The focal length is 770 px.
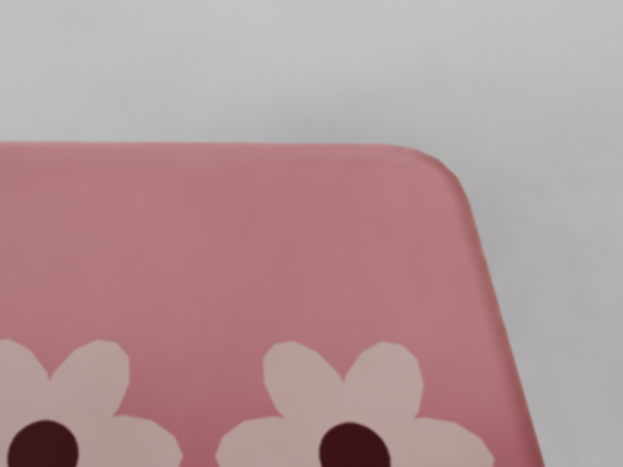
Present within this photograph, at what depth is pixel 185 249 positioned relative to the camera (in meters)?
0.107

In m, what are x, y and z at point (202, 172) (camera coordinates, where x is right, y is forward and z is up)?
(-0.016, 0.114, 0.009)

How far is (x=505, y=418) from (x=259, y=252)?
36 mm

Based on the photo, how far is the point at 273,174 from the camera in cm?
11.6

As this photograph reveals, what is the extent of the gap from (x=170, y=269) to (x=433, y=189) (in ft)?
0.136

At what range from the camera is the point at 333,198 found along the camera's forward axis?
11.6cm

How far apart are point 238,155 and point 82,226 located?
26mm

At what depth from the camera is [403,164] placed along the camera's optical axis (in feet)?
0.398

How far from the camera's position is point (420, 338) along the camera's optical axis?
4.18 inches

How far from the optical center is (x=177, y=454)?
0.092 metres

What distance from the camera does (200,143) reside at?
11.8 cm

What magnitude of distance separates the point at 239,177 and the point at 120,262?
23 mm

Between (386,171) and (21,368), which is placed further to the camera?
(386,171)

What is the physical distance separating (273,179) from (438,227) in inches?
0.95

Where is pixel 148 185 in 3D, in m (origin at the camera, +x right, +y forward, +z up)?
(-0.024, 0.111, 0.007)

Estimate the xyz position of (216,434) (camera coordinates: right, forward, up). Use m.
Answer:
(-0.012, 0.094, -0.024)

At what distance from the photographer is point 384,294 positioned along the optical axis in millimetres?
109

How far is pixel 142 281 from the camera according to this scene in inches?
4.05
